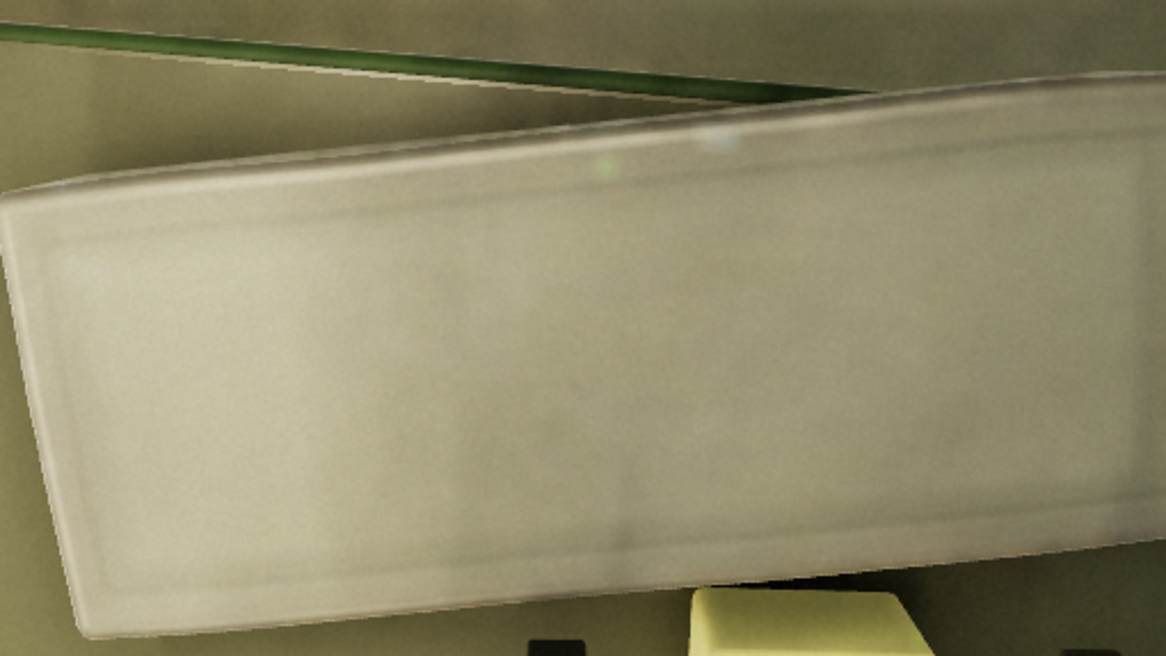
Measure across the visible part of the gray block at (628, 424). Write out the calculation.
True size ≈ 5.1 cm
Edge pixels: (598, 121), (645, 589)
Size in the image = √((645 - 598)² + (589 - 121)²) = 470 px
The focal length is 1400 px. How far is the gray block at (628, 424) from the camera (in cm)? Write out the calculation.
Distance = focal length × true size / size in the image = 1400 × 5.1 / 470 = 15.2 cm
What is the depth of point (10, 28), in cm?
17.0
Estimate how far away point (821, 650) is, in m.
0.17
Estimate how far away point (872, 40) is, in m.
0.88
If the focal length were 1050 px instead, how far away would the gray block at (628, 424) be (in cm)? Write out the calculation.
Distance = focal length × true size / size in the image = 1050 × 5.1 / 470 = 11.4 cm
